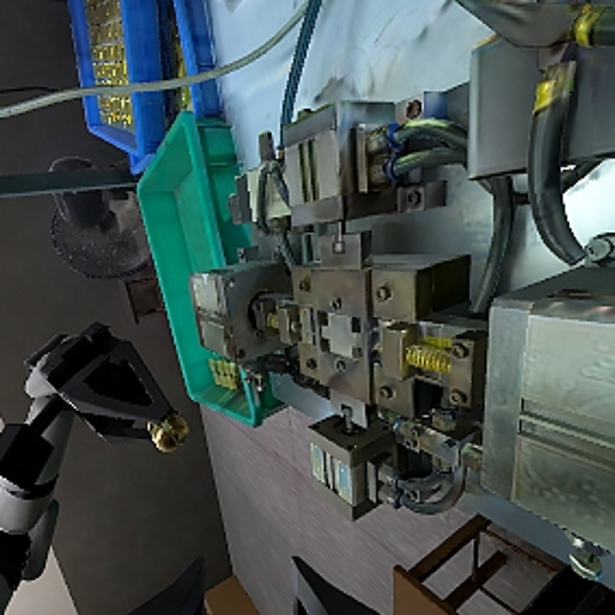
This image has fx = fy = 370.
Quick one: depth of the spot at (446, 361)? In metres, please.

roughly 0.219 metres

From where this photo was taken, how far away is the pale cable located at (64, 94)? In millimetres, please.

roughly 302 millimetres

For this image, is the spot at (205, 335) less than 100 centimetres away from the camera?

yep

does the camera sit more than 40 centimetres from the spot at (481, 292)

nope

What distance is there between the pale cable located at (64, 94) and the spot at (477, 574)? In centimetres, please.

roughly 141.6 centimetres

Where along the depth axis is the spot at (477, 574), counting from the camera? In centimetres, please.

roughly 109.2 centimetres

